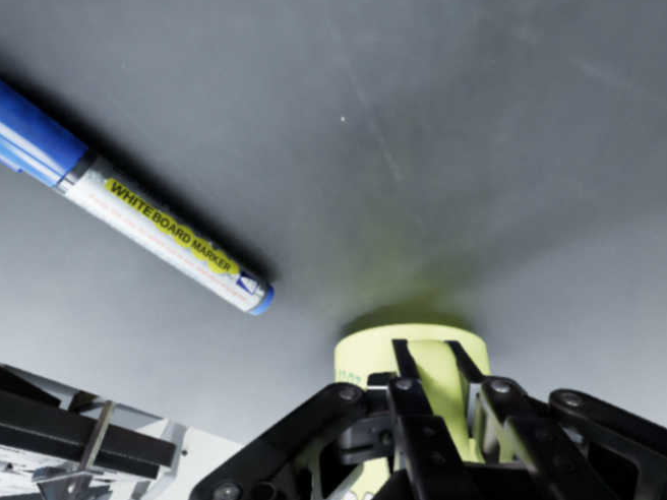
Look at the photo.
Of the two, the spot at (11, 253) and the whiteboard marker near (93, 180), the one nearest the camera is the whiteboard marker near (93, 180).
Of the two, the spot at (169, 68) and the spot at (163, 457), the one nearest the camera is the spot at (169, 68).
Of the two, the spot at (220, 299) and the spot at (89, 368), the one nearest the camera is the spot at (220, 299).
The spot at (477, 376) has a depth from the camera of 130 mm.
